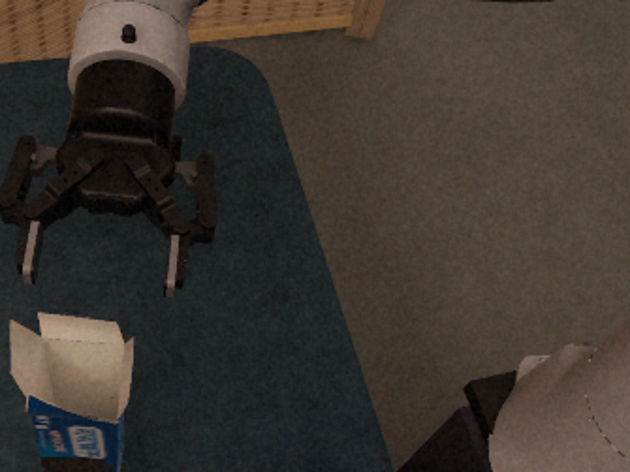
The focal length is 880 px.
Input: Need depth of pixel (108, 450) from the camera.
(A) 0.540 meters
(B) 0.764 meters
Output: A
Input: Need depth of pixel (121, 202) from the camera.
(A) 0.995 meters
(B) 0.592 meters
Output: B
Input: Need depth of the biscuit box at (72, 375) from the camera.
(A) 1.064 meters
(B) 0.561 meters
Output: B
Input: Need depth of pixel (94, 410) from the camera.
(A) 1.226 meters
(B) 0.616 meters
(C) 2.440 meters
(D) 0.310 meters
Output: B
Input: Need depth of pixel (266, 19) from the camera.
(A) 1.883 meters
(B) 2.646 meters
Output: A
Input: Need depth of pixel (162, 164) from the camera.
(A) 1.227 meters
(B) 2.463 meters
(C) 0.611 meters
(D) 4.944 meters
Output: C
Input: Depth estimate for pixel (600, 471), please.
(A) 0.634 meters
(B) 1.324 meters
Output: A
